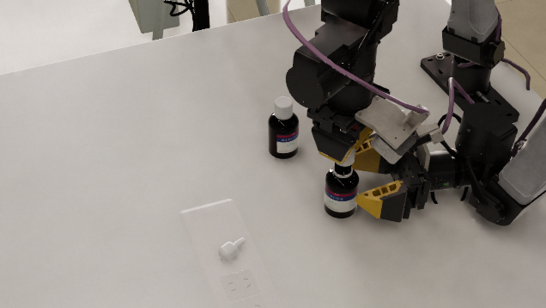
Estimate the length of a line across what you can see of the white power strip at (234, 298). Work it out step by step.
Physical span ≈ 8.6 cm
Endpoints: (214, 307), (273, 284)
Apparent span = √((273 - 214)² + (307 - 284)²) = 63 px
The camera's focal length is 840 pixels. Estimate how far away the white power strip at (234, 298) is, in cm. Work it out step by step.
Distance = focal length × physical span / apparent span = 840 × 8.6 / 63 = 114.7 cm
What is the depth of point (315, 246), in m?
1.18
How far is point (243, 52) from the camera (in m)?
1.52
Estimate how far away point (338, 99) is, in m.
1.06
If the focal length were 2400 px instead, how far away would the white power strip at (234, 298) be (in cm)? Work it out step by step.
Distance = focal length × physical span / apparent span = 2400 × 8.6 / 63 = 327.6 cm
